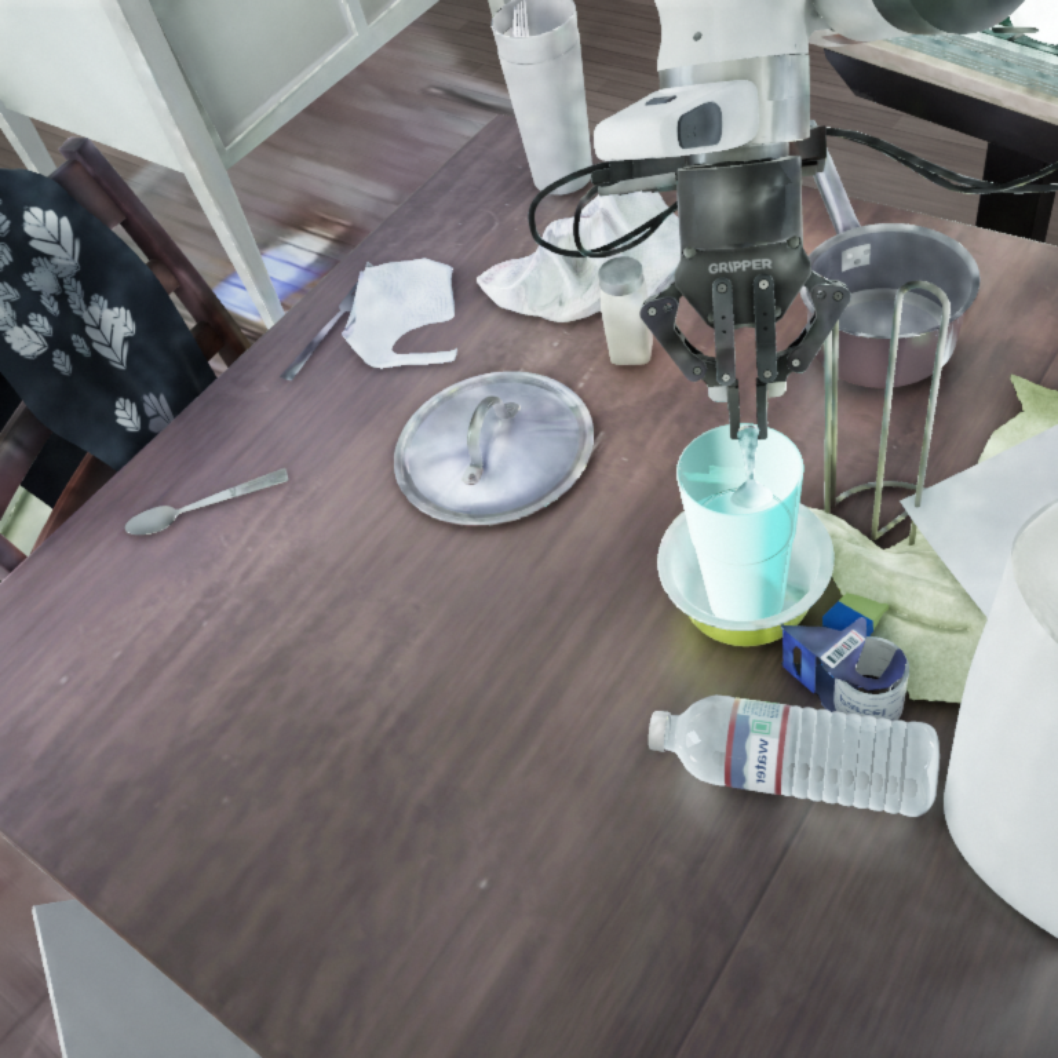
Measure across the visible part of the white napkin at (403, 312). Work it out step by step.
True span ≈ 11.3 cm
Edge pixels: (350, 315), (454, 310)
Apparent span = √((454 - 350)² + (315 - 310)²) = 104 px
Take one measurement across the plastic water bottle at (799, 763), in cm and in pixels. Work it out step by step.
True span ≈ 6.3 cm
Edge pixels: (795, 797), (808, 706)
Apparent span = √((808 - 795)² + (797 - 706)²) = 92 px
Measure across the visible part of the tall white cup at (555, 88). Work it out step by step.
True span ≈ 8.1 cm
Edge pixels: (511, 99), (583, 82)
Apparent span = √((583 - 511)² + (99 - 82)²) = 74 px
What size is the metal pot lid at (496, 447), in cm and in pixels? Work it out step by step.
True span ≈ 19.4 cm
Edge pixels: (396, 480), (590, 416)
Apparent span = √((590 - 396)² + (480 - 416)²) = 204 px
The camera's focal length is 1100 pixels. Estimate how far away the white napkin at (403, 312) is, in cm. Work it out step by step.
Distance = focal length · true span / apparent span = 1100 · 11.3 / 104 = 119.5 cm
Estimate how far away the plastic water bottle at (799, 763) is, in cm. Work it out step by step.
Distance = focal length · true span / apparent span = 1100 · 6.3 / 92 = 75.3 cm
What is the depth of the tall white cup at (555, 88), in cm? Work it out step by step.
Distance = focal length · true span / apparent span = 1100 · 8.1 / 74 = 120.4 cm
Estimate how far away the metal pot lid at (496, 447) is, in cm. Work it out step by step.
Distance = focal length · true span / apparent span = 1100 · 19.4 / 204 = 104.6 cm
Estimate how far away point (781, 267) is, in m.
0.68
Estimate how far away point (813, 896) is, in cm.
74.6
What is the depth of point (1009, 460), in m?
0.84
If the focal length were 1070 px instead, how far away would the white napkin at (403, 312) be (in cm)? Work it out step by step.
Distance = focal length · true span / apparent span = 1070 · 11.3 / 104 = 116.3 cm
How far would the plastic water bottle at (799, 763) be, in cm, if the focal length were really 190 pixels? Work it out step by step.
Distance = focal length · true span / apparent span = 190 · 6.3 / 92 = 13.0 cm
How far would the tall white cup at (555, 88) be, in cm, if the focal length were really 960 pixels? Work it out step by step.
Distance = focal length · true span / apparent span = 960 · 8.1 / 74 = 105.1 cm
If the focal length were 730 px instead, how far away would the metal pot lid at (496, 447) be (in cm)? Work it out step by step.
Distance = focal length · true span / apparent span = 730 · 19.4 / 204 = 69.4 cm
